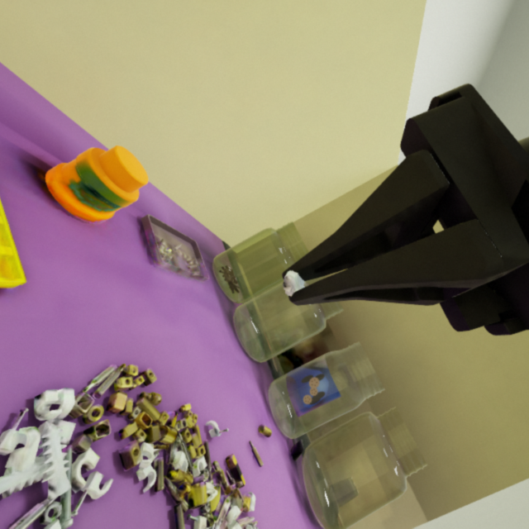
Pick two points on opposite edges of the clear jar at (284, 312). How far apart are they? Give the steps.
Actual span ≈ 9.8 cm
Edges: (271, 288), (300, 342)
Apparent span = √((300 − 271)² + (342 − 288)²) = 61 px
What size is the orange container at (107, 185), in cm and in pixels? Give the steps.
Actual span ≈ 7.2 cm
Edges: (62, 206), (135, 157)
Apparent span = √((135 − 62)² + (206 − 157)²) = 88 px
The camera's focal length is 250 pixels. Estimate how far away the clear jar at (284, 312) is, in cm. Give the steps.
Depth = focal length × actual span ÷ apparent span = 250 × 9.8 ÷ 61 = 40.2 cm
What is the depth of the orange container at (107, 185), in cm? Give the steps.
Depth = focal length × actual span ÷ apparent span = 250 × 7.2 ÷ 88 = 20.5 cm
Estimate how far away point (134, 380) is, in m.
0.188
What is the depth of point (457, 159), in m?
0.096
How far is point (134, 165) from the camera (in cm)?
22.8
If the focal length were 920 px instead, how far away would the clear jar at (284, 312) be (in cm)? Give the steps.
Depth = focal length × actual span ÷ apparent span = 920 × 9.8 ÷ 61 = 147.8 cm
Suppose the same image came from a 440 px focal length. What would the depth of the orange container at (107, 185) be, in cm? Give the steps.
Depth = focal length × actual span ÷ apparent span = 440 × 7.2 ÷ 88 = 36.0 cm
